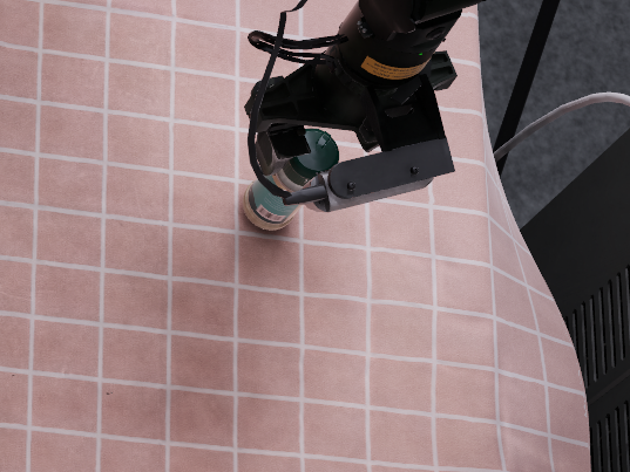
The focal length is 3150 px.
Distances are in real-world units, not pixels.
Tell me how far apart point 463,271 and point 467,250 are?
1.7cm

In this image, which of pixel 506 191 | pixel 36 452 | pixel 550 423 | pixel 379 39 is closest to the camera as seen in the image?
pixel 379 39

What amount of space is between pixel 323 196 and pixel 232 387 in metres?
0.233

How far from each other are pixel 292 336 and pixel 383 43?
299mm

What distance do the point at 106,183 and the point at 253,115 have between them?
0.896ft

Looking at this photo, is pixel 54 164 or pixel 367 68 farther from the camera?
pixel 54 164

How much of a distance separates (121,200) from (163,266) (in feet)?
0.177

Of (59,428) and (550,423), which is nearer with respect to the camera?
(59,428)

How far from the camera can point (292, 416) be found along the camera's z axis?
2137mm

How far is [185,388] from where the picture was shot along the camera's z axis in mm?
2118

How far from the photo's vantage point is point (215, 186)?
2181 mm

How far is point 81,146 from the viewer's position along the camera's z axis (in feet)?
7.076

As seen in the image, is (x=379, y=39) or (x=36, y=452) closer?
(x=379, y=39)

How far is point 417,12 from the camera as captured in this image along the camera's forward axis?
6.186 ft

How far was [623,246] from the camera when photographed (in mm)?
2441

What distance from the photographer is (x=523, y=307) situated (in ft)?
7.384

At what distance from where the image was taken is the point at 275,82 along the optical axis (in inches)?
79.94

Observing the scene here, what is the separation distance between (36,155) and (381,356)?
275mm

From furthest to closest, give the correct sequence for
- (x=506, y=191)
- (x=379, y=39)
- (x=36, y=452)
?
(x=506, y=191), (x=36, y=452), (x=379, y=39)

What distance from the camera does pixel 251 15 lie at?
2.240 m

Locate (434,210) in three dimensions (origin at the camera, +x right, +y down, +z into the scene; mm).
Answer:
(85, -18, 2232)

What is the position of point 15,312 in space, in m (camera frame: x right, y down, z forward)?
(-0.199, 0.051, 2.096)

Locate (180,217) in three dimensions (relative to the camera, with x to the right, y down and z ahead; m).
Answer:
(-0.093, -0.013, 2.162)
